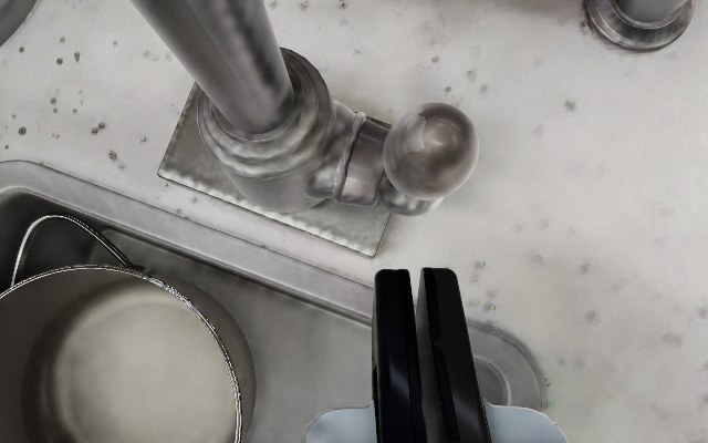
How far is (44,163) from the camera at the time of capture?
199 mm

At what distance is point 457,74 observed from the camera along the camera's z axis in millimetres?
200

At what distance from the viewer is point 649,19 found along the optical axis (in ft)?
0.623

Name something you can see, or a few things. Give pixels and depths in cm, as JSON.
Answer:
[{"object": "tap lever", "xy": [404, 185], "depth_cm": 10.3}]

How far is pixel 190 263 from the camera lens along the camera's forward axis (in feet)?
0.858

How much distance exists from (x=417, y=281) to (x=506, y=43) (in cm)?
10.7

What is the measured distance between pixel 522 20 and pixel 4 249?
0.810 ft

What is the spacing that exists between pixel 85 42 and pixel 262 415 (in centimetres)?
19.9

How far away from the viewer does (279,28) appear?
203 mm

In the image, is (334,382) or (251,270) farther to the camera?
(334,382)

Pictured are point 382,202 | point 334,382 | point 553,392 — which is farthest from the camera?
point 334,382

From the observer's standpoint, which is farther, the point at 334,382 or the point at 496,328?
the point at 334,382

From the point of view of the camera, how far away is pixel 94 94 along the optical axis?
0.660 feet

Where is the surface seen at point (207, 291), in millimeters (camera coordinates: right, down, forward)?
(-80, 39, 260)

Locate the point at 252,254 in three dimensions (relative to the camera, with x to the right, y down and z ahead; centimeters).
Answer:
(-4.1, 1.3, 19.2)

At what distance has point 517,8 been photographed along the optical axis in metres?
0.202

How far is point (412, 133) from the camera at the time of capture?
9.2 centimetres

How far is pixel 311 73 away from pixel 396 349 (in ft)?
0.277
